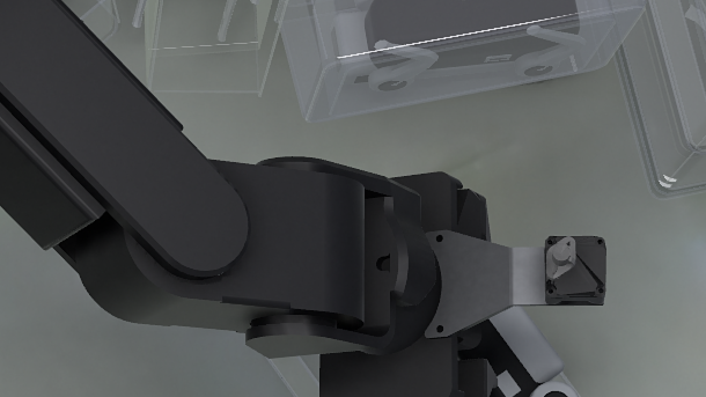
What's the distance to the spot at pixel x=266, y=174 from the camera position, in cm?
99.7

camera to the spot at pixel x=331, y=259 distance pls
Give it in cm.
100.1

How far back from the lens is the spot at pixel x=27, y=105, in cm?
94.7

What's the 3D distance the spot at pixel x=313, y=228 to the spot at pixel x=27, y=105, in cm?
12.9

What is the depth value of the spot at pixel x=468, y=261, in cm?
107.5

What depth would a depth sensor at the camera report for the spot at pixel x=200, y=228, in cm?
96.7

